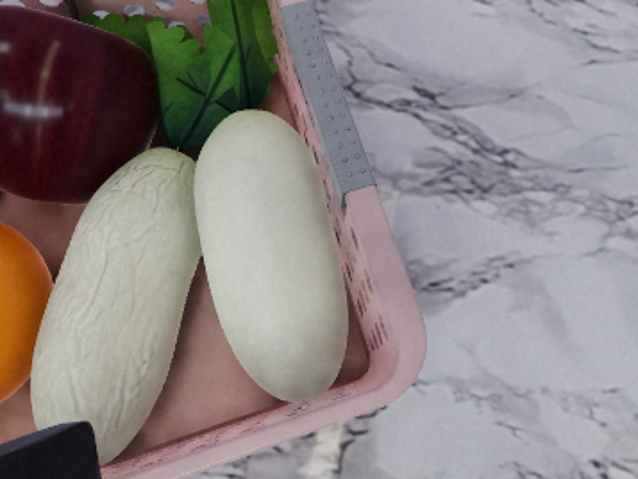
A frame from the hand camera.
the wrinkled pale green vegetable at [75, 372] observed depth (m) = 0.191
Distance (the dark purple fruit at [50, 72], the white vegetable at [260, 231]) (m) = 0.097
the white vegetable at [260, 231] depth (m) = 0.192
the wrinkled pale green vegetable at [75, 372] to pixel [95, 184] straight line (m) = 0.079
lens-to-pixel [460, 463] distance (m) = 0.214
